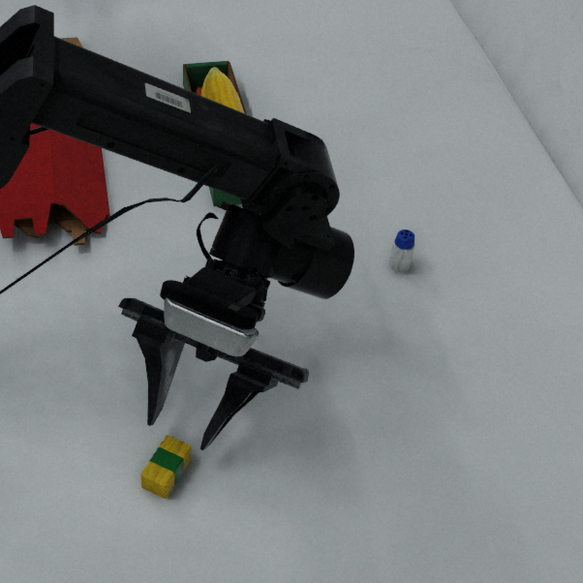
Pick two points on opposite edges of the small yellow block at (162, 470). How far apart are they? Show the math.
Real span ≈ 4.9 cm
Edges: (150, 491), (181, 441)
Span in the image = √((181 − 150)² + (491 − 441)²) = 59 px
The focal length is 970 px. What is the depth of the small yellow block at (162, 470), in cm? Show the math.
Distance from the camera = focal length × real span ÷ span in the image = 970 × 4.9 ÷ 59 = 80.6 cm
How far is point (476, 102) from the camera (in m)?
1.227
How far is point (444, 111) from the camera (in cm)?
121.0
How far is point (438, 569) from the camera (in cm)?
78.2
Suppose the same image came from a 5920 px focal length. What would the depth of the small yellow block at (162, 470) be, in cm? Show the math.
Distance from the camera = focal length × real span ÷ span in the image = 5920 × 4.9 ÷ 59 = 491.7 cm
